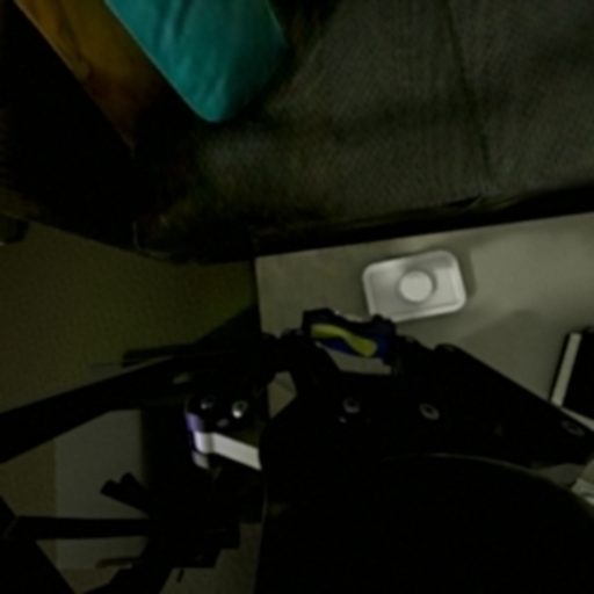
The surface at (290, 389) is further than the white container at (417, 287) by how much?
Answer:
About 55 millimeters
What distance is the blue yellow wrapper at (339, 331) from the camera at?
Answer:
About 136 millimeters
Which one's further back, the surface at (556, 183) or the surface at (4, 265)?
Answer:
The surface at (4, 265)
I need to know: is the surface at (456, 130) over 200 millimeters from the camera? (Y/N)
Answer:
Y
